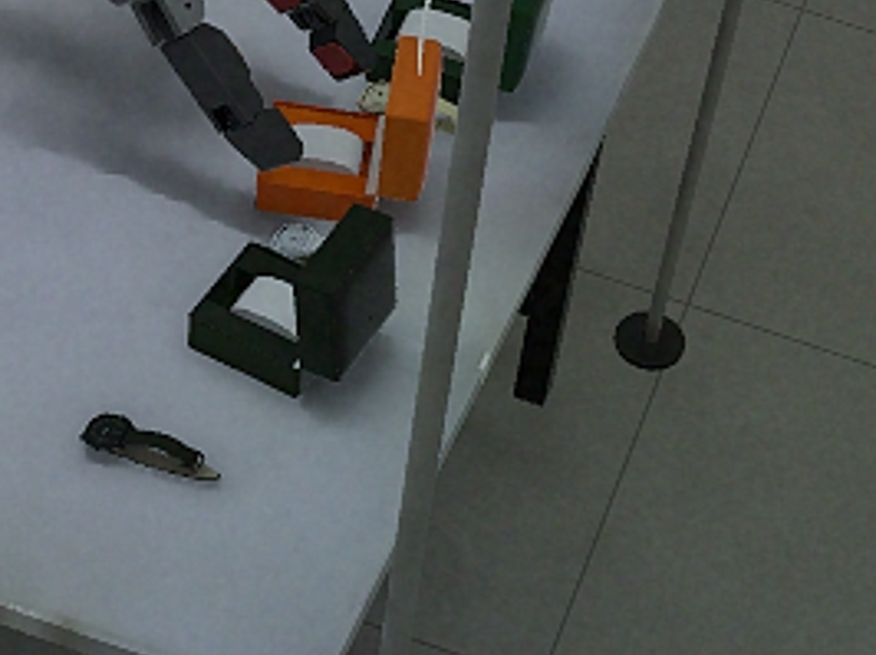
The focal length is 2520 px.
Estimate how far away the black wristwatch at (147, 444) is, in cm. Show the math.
True span: about 10.2 cm
Edges: (86, 424), (207, 465)
Span in the image = sqrt((207 - 86)^2 + (465 - 424)^2) = 128 px
Depth = focal length * true span / span in the image = 2520 * 10.2 / 128 = 200.8 cm
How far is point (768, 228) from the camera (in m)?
3.293
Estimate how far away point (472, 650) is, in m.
2.804
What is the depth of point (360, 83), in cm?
231.7
